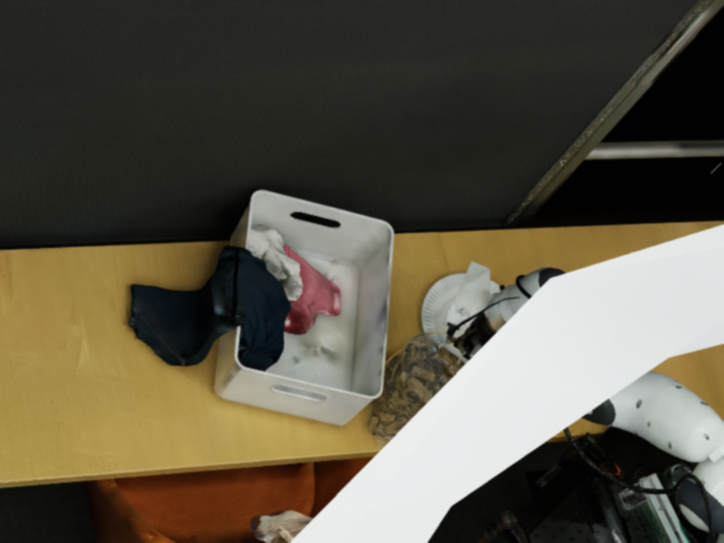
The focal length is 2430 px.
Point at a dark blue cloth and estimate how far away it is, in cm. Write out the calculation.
Location: (227, 291)
Opposite edges: (131, 301), (290, 311)
Span in pixels = √((290 − 131)² + (311 − 301)²) = 159 px
True span ≈ 29.6 cm
Depth = focal length × true span ÷ span in pixels = 2430 × 29.6 ÷ 159 = 452.4 cm
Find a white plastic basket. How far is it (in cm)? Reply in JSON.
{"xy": [339, 350], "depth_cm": 465.4}
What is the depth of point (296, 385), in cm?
442.8
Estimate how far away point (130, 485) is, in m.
4.72
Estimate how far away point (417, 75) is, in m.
4.33
